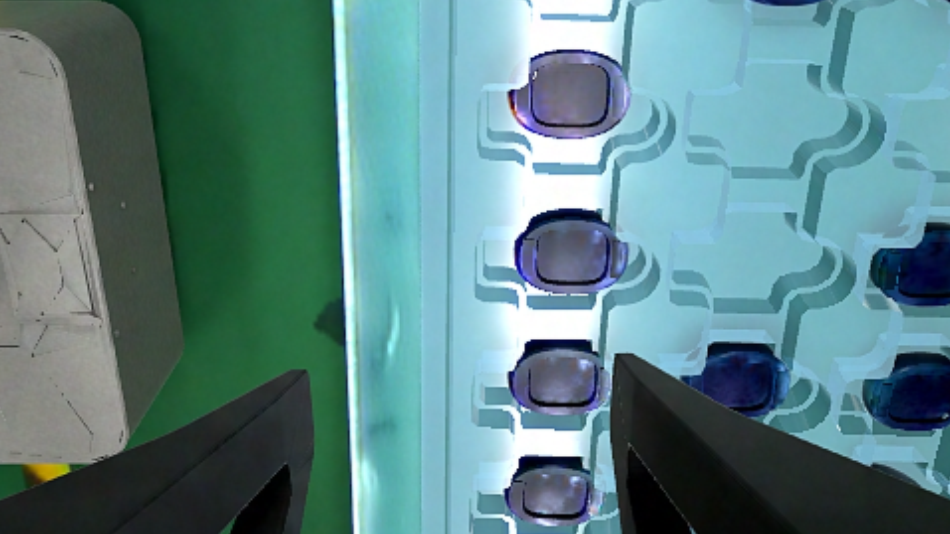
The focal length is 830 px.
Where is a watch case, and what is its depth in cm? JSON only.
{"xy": [587, 259], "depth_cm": 23.0}
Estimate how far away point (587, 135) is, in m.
0.216
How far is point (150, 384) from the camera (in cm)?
100.0
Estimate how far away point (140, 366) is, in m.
0.971
